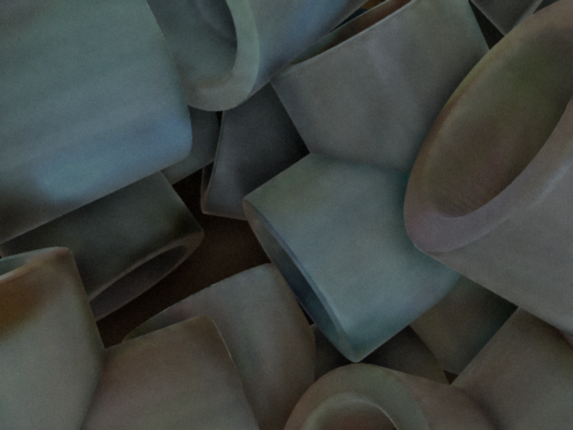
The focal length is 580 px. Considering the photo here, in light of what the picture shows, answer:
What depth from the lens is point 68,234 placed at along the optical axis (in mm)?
96

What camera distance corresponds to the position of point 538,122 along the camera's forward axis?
79 mm

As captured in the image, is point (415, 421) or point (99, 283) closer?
point (415, 421)

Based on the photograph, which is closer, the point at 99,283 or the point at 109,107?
the point at 109,107

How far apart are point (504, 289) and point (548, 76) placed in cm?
2.9

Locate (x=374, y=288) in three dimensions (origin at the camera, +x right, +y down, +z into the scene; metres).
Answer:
(0.013, 0.011, 0.084)

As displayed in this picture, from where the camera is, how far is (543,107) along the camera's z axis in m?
0.077

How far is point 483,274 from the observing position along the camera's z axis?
0.208ft

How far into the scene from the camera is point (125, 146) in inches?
3.05

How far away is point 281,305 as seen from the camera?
0.104 m

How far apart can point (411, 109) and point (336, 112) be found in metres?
0.011

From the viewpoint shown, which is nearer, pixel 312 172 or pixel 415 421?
pixel 415 421

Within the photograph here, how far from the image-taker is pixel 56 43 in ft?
0.229

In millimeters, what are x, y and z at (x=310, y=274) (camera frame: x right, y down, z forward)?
(3, 8, 82)

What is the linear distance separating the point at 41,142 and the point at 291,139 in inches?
2.10

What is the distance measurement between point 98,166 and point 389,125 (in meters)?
0.041

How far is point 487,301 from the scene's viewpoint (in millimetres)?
93

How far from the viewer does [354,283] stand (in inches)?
3.27

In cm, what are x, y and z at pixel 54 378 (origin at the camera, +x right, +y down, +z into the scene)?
(-2.4, 1.7, 6.0)

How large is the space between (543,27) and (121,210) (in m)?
0.069

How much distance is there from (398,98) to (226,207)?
0.164ft
